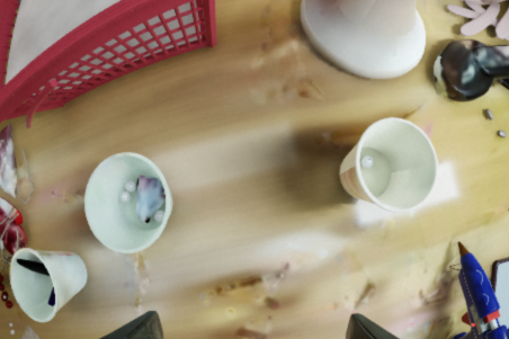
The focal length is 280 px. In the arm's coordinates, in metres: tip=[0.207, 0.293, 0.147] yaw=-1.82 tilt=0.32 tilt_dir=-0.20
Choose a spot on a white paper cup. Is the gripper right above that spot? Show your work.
White paper cup: at (383, 185)
Spot straight below the gripper: (258, 249)
Gap right in the image ≈ 0.121 m
Gap up in the image ≈ 0.065 m
Image right, in the arm's axes = (cos(yaw), sin(yaw)) = (cos(-1.82), sin(-1.82)) = (-0.247, -0.969)
Image up, in the arm's axes = (-sin(yaw), cos(yaw)) = (0.969, -0.247)
Move = gap right × image right + gap up × image up = 0.121 × (-0.247, -0.969) + 0.065 × (0.969, -0.247) = (0.033, -0.133) m
New position = tip + move = (0.207, 0.293) + (0.033, -0.133) = (0.240, 0.160) m
Length of the move = √(0.033² + (-0.133)²) = 0.137 m
Lined up (within 0.02 m)? 0.137 ≥ 0.02, so no
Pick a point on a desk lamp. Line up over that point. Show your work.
Desk lamp: at (385, 16)
Spot straight below the gripper: (258, 249)
Gap right in the image ≈ 0.112 m
Gap up in the image ≈ 0.221 m
Image right, in the arm's axes = (cos(yaw), sin(yaw)) = (cos(-1.82), sin(-1.82)) = (-0.247, -0.969)
Image up, in the arm's axes = (-sin(yaw), cos(yaw)) = (0.969, -0.247)
Move = gap right × image right + gap up × image up = 0.112 × (-0.247, -0.969) + 0.221 × (0.969, -0.247) = (0.186, -0.163) m
New position = tip + move = (0.207, 0.293) + (0.186, -0.163) = (0.393, 0.130) m
Length of the move = √(0.186² + (-0.163)²) = 0.247 m
Lined up to begin with (within 0.02 m)? 0.247 ≥ 0.02, so no
